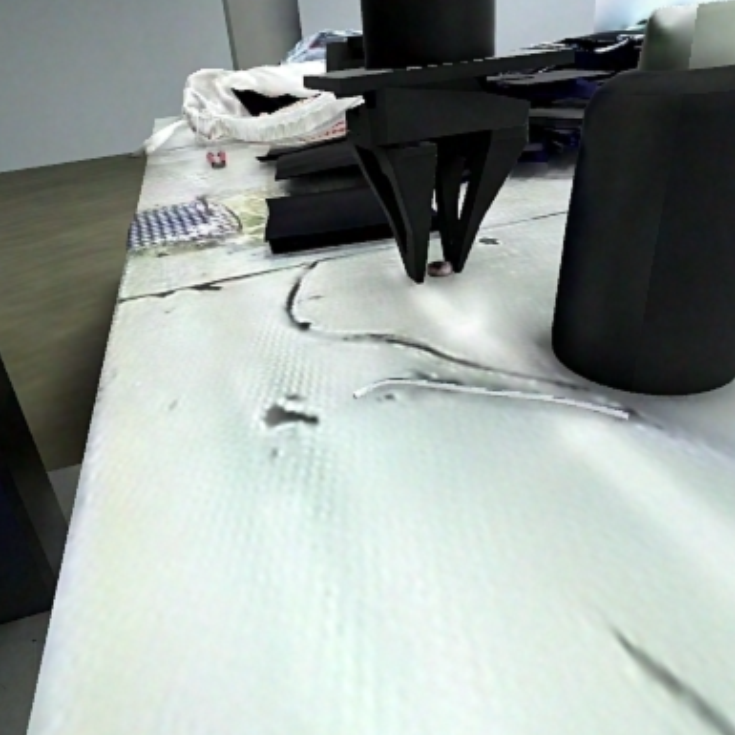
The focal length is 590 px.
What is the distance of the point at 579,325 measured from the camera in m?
0.202

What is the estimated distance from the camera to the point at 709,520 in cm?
15.3

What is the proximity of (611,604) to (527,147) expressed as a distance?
406 mm

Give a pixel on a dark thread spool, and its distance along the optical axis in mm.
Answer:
(665, 287), 178 mm

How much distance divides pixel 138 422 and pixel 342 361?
8.0 centimetres

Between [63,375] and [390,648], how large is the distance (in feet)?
6.514

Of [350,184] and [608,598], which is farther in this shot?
[350,184]

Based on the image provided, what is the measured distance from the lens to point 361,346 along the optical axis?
0.799ft

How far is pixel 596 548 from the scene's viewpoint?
147 mm

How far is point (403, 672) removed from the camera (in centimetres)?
12.4

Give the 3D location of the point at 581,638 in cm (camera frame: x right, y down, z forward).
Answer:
(4.3, 5.4, 12.8)

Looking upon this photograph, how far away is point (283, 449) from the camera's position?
18.8 cm

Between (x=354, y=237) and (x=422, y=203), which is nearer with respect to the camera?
(x=422, y=203)

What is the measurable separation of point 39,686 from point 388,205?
0.234 metres

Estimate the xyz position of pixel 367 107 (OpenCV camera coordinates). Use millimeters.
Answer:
(0, -106, 229)

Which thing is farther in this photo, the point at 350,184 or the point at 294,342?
the point at 350,184

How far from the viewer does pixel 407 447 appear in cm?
18.5

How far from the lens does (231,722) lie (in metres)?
0.118
